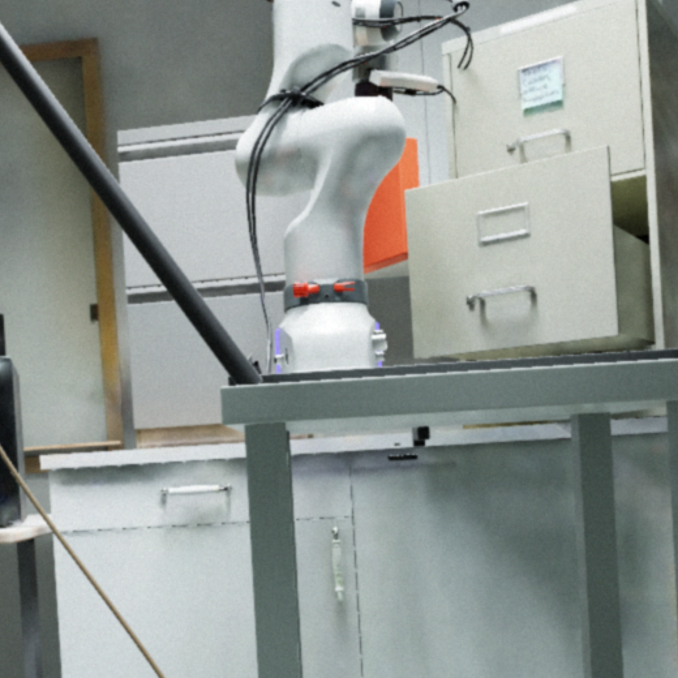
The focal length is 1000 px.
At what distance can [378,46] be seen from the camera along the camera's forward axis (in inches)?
79.77

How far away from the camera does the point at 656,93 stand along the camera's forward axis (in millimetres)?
1971

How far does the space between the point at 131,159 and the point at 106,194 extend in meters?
1.21

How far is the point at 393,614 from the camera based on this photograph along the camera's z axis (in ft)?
6.34

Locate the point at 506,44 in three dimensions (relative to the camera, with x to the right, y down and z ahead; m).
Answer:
(0.312, -0.554, 2.064)

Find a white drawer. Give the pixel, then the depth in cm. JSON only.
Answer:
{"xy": [164, 505], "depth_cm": 194.6}

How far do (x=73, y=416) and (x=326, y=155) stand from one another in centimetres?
172.3

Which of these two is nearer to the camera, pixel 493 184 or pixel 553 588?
pixel 493 184

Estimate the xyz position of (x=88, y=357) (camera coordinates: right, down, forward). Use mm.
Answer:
(-736, 52, 2902)

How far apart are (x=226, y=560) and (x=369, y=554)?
28.2 cm

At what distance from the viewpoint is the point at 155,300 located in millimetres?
2138

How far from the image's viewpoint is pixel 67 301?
2917mm

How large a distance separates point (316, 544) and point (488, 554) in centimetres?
33.0

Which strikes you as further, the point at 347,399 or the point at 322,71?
the point at 322,71

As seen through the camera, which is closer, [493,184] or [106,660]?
[493,184]

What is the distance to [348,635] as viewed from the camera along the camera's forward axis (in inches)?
75.89

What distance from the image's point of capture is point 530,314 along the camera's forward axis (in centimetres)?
173.9

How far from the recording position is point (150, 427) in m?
2.09
